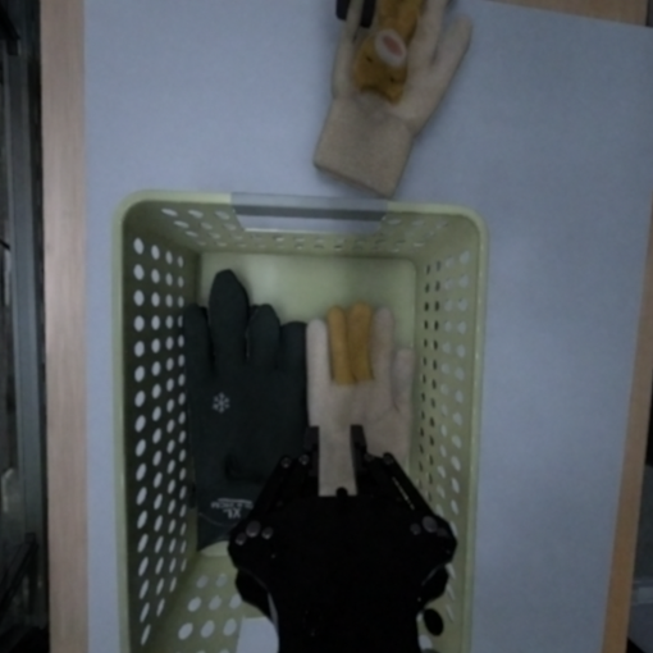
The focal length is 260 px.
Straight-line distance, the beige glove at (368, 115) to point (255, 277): 153 millimetres.
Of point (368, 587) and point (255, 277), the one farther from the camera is point (255, 277).
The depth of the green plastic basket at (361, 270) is 226 millimetres.
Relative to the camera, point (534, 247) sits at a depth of 241 millimetres.
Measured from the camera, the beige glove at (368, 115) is 204 millimetres away.
